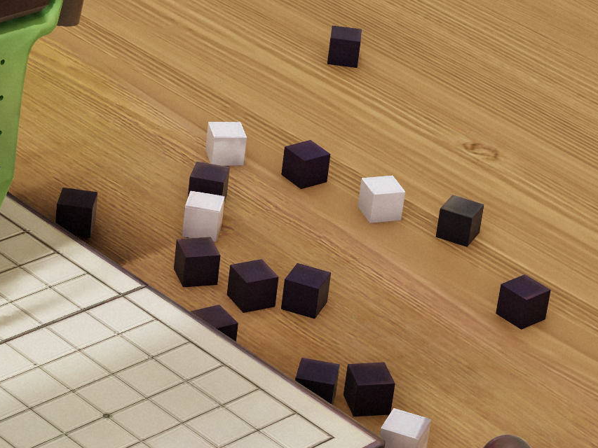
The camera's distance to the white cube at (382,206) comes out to 75.1 centimeters.
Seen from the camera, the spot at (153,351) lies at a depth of 64.6 centimeters.
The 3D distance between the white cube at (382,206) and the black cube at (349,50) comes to 11.1 centimeters.
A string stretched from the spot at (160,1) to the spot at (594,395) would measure 27.4 centimeters.
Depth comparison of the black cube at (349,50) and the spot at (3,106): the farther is the black cube at (349,50).
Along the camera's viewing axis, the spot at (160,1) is 88.0 centimeters out.
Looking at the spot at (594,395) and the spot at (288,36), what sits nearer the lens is the spot at (594,395).
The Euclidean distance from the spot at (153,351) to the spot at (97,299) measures 2.9 centimeters.
